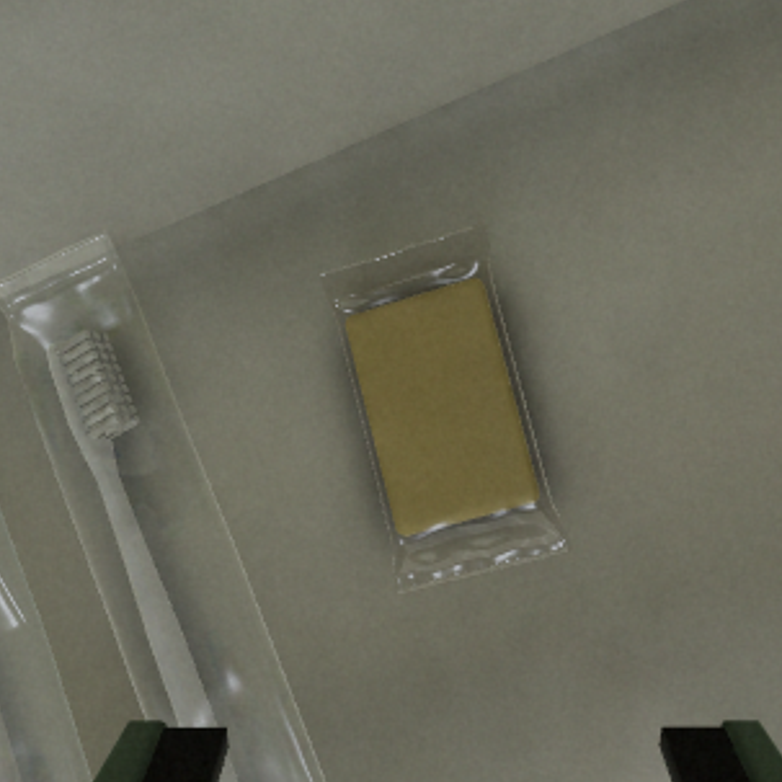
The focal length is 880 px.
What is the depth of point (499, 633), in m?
0.20
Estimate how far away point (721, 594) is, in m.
0.19
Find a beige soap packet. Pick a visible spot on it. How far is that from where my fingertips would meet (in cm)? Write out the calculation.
Where the fingertips would meet: pixel (442, 771), depth ≈ 11.3 cm
Beige soap packet: pixel (471, 445), depth ≈ 19.6 cm
Ahead = object depth - fingertip depth = 19.6 - 11.3 = 8.3 cm
Right of the fingertips ≈ 0.8 cm
Down from the fingertips ≈ -4.6 cm
Distance = √(ahead² + right² + down²) = √(8.3² + 0.8² + (-4.6)²) = 9.5 cm
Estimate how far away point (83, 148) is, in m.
0.18
